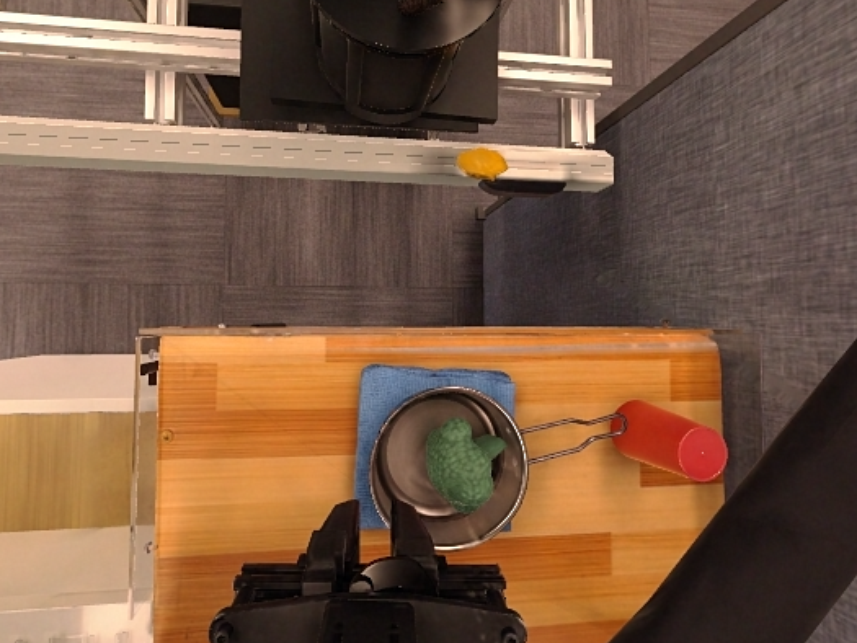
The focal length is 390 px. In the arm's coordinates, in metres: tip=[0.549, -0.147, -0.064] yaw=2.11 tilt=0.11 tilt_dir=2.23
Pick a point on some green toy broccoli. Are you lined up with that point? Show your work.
Green toy broccoli: at (457, 459)
Spot straight below the gripper: (370, 490)
Error right in the image: about 0.047 m
Error up in the image: about 0.021 m
Image right, in the arm's axes = (cos(yaw), sin(yaw)) = (cos(2.11), sin(2.11)) = (-0.513, 0.858)
Image up, in the arm's axes = (-sin(yaw), cos(yaw)) = (-0.858, -0.513)
Move = error right * image right + error up * image up = 0.047 * (-0.513, 0.858) + 0.021 * (-0.858, -0.513) = (-0.042, 0.030) m
New position = tip + move = (0.549, -0.147) + (-0.042, 0.030) = (0.507, -0.117) m
Distance to move = sqrt((-0.042)^2 + 0.030^2) = 0.052 m
Lined up (within 0.02 m)? 0.052 >= 0.02, so no
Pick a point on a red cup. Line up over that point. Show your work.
Red cup: at (709, 454)
Spot straight below the gripper: (370, 490)
Error right in the image: about 0.200 m
Error up in the image: about 0.018 m
Image right, in the arm's axes = (cos(yaw), sin(yaw)) = (cos(2.11), sin(2.11)) = (-0.513, 0.858)
Image up, in the arm's axes = (-sin(yaw), cos(yaw)) = (-0.858, -0.513)
Move = error right * image right + error up * image up = 0.200 * (-0.513, 0.858) + 0.018 * (-0.858, -0.513) = (-0.118, 0.162) m
New position = tip + move = (0.549, -0.147) + (-0.118, 0.162) = (0.431, 0.015) m
Distance to move = sqrt((-0.118)^2 + 0.162^2) = 0.200 m
Already lined up (within 0.02 m)? 0.200 >= 0.02, so no
